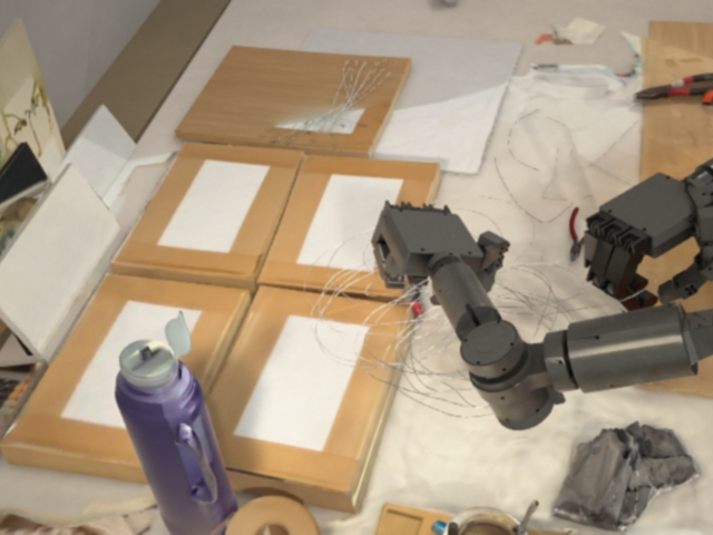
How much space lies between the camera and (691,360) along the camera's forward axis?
3.044ft

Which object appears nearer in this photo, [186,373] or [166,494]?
[186,373]

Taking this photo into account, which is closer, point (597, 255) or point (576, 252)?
point (597, 255)

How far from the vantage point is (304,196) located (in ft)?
5.46

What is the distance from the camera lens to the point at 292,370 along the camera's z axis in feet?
4.52

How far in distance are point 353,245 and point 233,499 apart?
0.51 m

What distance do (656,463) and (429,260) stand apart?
15.99 inches

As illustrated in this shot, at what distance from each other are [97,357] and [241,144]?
22.85 inches

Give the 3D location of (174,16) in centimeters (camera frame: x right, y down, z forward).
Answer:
(-42.4, -58.4, 226.9)

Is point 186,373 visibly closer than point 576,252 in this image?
Yes

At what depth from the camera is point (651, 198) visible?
1210mm

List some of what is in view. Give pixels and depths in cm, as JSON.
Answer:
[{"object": "flat rectangular wooden board", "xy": [279, 99], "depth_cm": 192.3}, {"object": "grey rag", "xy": [626, 479], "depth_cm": 122.3}, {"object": "purple thermos", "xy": [179, 453], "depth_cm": 107.0}]

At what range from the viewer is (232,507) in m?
1.19

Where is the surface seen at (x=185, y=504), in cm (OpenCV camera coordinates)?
(-19.9, 27.5, 113.5)

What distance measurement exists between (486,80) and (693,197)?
0.82 meters

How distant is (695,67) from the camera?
1.92 m

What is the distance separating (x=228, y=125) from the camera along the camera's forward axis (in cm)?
187.3

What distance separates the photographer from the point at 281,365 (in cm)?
138.6
